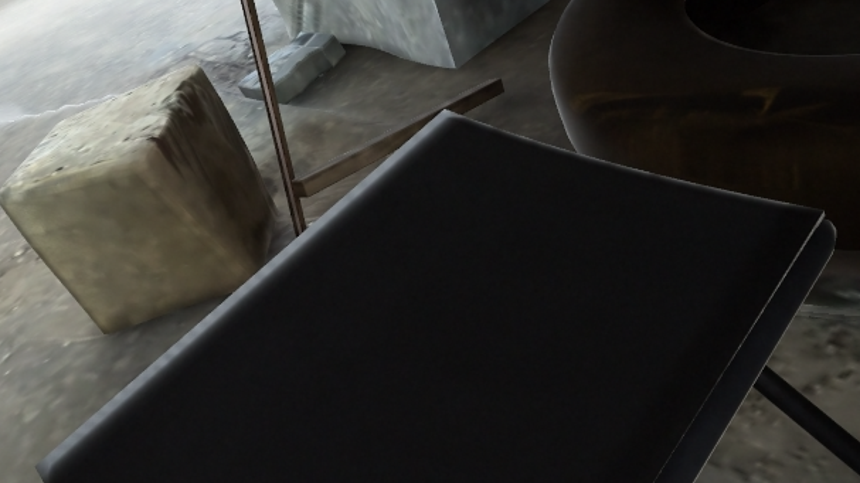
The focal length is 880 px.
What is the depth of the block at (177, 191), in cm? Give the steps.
Actual size ≈ 21.1 cm
Endpoints: (39, 257), (252, 156)
Size in the image = √((252 − 39)² + (257 − 156)²) = 236 px
Depth = focal length × actual size ÷ size in the image = 880 × 21.1 ÷ 236 = 78.7 cm
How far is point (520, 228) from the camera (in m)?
0.372
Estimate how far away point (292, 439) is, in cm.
31.2
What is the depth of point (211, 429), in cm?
32.9
